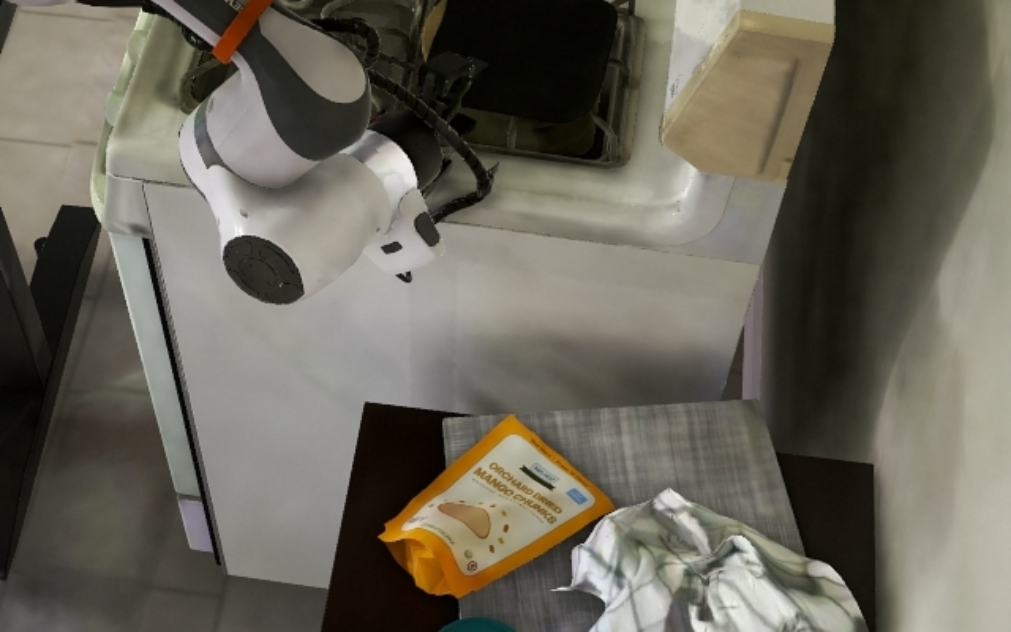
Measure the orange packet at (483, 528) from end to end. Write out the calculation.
True size ≈ 19.1 cm
Opposite edges: (417, 586), (565, 459)
Size in the image = √((565 - 417)² + (586 - 459)²) = 195 px
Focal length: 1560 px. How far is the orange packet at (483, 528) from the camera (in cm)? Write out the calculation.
Distance = focal length · true size / size in the image = 1560 · 19.1 / 195 = 152.8 cm
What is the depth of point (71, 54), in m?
2.801
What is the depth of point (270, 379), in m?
1.772
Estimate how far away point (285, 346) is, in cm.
171.2
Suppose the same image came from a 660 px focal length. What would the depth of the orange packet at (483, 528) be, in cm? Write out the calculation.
Distance = focal length · true size / size in the image = 660 · 19.1 / 195 = 64.6 cm
